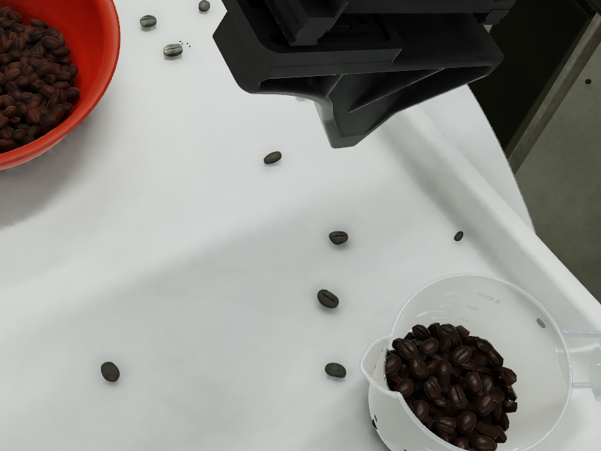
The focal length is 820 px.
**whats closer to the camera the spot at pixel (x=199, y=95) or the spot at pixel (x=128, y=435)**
The spot at pixel (x=128, y=435).

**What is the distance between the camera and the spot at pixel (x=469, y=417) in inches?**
Approx. 15.8 in.

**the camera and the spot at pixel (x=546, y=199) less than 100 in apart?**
Yes.

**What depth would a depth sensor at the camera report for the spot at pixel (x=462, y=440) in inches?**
Approx. 15.6 in.

